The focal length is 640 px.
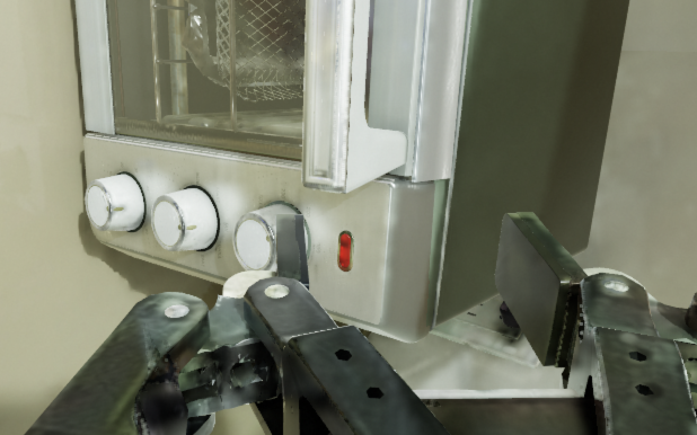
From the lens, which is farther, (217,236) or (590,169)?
(590,169)

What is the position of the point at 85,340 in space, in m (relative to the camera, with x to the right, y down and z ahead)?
(-0.207, 0.097, 0.483)

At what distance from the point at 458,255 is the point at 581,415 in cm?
24.8

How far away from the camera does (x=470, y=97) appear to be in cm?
31.8

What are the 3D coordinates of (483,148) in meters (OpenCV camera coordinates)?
(0.069, -0.035, 0.338)

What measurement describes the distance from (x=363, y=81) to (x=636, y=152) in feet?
1.66

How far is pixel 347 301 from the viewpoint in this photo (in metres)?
0.32

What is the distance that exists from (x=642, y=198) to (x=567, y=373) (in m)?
0.54

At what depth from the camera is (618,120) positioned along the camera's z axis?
2.345ft

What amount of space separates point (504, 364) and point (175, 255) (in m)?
0.30

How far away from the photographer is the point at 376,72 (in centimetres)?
29.2

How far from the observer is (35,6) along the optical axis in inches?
16.34

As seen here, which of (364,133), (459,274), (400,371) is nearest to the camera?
(364,133)

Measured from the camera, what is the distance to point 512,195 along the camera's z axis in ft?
1.24

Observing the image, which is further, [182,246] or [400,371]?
[400,371]

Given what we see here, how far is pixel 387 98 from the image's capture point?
0.29 metres

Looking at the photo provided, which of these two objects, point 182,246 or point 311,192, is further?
point 182,246

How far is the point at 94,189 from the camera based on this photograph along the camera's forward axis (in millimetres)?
388

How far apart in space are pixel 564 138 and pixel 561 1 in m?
0.09

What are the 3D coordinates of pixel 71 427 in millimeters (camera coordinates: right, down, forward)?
(-37, 28, 82)

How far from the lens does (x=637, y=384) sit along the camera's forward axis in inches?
3.58

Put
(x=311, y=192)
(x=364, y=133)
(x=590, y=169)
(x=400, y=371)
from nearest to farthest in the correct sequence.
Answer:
(x=364, y=133)
(x=311, y=192)
(x=590, y=169)
(x=400, y=371)
